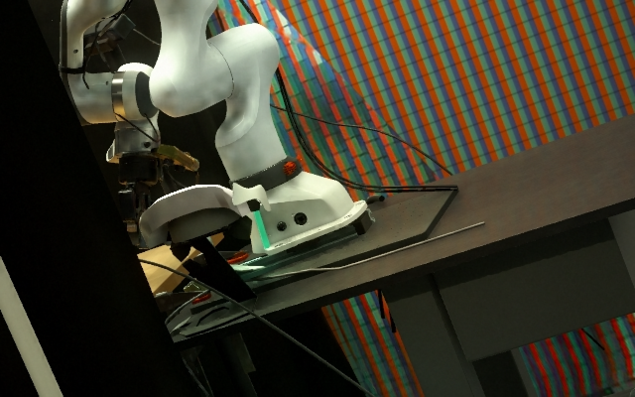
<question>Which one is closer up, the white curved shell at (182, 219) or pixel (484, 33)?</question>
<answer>The white curved shell at (182, 219).</answer>
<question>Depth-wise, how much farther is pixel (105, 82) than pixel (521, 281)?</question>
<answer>49 centimeters.</answer>
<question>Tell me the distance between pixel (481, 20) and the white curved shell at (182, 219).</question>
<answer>107 centimeters.</answer>
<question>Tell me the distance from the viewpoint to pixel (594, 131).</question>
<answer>318 centimeters.</answer>
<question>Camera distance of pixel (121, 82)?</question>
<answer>324 centimeters.</answer>
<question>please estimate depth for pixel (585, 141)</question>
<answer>312 centimeters.</answer>
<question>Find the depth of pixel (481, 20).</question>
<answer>371 centimeters.</answer>
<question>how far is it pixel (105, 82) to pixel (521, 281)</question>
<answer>95 centimeters.</answer>
